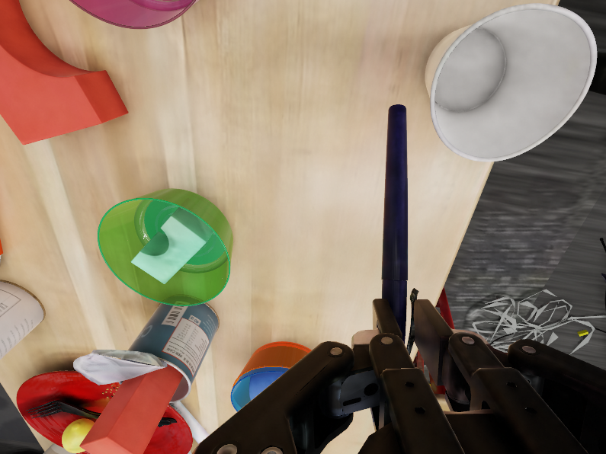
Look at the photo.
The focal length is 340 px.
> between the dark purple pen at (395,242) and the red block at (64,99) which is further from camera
red block
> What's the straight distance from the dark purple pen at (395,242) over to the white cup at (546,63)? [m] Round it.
0.15
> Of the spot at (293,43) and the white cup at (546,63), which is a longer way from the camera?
spot at (293,43)
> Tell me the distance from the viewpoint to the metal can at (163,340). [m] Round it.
0.35
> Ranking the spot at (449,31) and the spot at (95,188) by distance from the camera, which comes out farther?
spot at (95,188)
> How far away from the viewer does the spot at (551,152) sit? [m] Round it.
1.16
